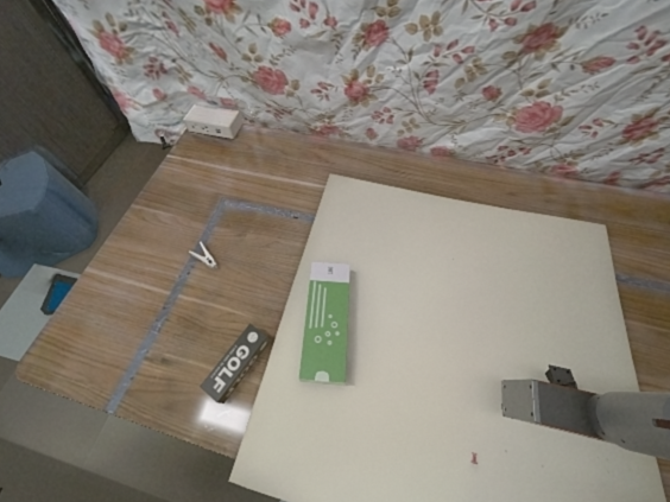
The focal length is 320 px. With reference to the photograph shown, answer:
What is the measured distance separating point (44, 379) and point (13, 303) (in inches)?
38.62

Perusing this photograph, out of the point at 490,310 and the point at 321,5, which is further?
the point at 490,310

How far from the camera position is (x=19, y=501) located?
121.3cm

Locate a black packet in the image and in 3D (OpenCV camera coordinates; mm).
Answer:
(251, 345), at (-151, 161, 574)

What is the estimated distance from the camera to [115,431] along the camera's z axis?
4.302 ft

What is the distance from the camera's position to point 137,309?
63.9cm

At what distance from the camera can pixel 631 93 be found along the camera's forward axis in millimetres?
603

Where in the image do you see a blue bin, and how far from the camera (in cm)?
(8,222), 132.6 cm

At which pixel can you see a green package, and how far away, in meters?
(322, 335), 0.559 meters

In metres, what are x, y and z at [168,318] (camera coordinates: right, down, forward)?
(-0.334, 0.128, 0.632)

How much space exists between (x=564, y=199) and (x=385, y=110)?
471 mm

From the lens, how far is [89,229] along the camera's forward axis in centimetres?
163.1

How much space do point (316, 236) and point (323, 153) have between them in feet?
0.859

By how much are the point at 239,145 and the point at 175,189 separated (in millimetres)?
206

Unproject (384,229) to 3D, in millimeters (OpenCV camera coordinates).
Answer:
(105, -54, 711)

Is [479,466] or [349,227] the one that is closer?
[479,466]

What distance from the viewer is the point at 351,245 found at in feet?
2.273

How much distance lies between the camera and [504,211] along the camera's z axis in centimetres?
73.2

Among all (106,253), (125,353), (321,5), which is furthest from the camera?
(106,253)

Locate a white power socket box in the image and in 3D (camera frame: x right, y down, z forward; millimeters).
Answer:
[222,126], at (-306, -341, 811)

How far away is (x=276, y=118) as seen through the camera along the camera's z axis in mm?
839
